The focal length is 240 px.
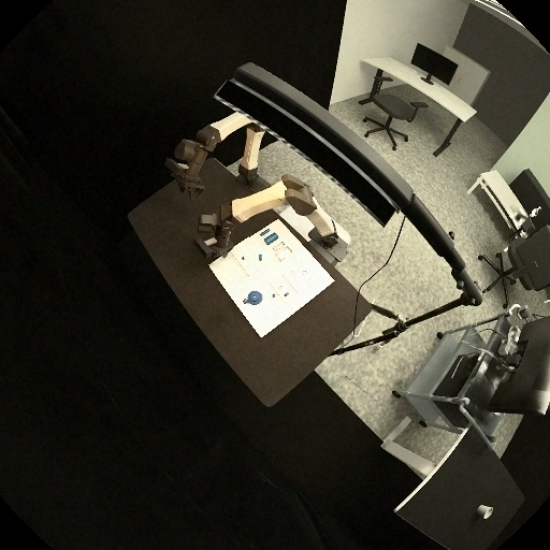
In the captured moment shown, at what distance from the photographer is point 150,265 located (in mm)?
1829

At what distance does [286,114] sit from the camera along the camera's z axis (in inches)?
13.29

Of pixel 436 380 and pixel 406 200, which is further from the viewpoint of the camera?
pixel 436 380

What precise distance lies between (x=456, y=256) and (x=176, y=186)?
50.77 inches

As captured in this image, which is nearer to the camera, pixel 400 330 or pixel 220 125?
pixel 220 125

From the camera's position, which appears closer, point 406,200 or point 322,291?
point 406,200

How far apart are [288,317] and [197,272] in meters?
0.437

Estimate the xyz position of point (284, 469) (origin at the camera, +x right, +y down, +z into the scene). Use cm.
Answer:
(6.3, 134.7, 130.2)

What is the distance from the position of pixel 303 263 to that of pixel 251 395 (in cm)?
102.6

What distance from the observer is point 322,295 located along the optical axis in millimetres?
989

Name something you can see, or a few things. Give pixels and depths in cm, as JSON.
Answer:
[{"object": "cart", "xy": [475, 378], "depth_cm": 85.0}, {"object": "light stand", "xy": [319, 146], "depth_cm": 34.4}, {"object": "white task board", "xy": [251, 273], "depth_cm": 100.0}]

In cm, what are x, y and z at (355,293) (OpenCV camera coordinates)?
(34.0, 8.0, 99.3)

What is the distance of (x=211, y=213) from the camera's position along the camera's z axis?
113.0 cm

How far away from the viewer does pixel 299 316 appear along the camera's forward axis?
3.143 feet

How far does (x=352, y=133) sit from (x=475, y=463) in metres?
1.566

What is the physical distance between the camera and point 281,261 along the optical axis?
1033 millimetres

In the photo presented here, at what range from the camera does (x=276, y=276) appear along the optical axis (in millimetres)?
1001

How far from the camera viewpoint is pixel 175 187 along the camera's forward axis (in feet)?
3.922
